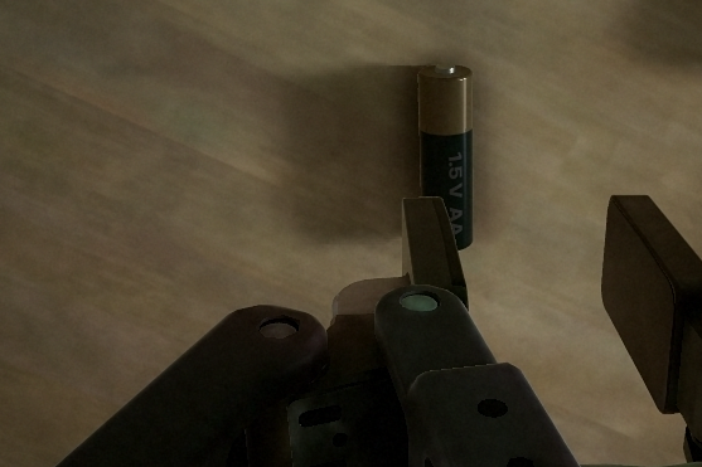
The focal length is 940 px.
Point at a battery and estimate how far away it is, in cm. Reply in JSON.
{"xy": [444, 132], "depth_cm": 23.9}
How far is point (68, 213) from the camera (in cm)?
26.1
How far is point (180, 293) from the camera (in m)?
0.271
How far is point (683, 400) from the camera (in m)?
0.132
